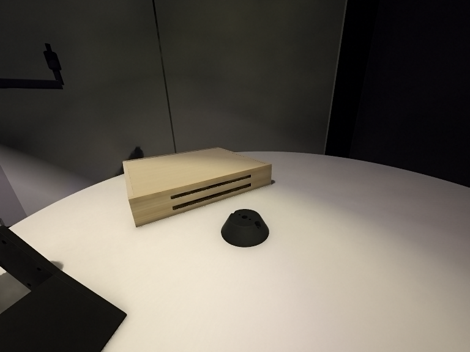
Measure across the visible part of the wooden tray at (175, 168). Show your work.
Physical size ≈ 29.6 cm
Opposite edges: (127, 194), (271, 172)
Size in pixels = √((271 - 127)² + (194 - 172)²) = 146 px
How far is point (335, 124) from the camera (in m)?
1.068
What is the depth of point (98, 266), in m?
0.217
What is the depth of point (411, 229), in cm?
26.2
